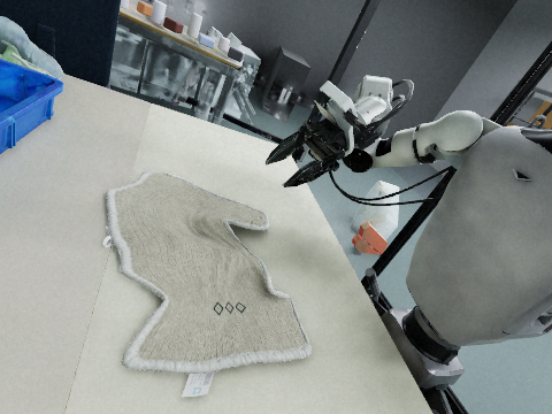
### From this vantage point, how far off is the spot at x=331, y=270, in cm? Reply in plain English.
The depth of the spot at x=331, y=270 is 54.2 cm.

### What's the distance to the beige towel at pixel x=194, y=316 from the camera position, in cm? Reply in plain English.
From where the picture was taken, the beige towel at pixel x=194, y=316 is about 35.1 cm away.

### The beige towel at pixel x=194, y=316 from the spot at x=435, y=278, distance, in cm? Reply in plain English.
The vector from the beige towel at pixel x=194, y=316 to the spot at x=435, y=278 has a length of 34.8 cm.

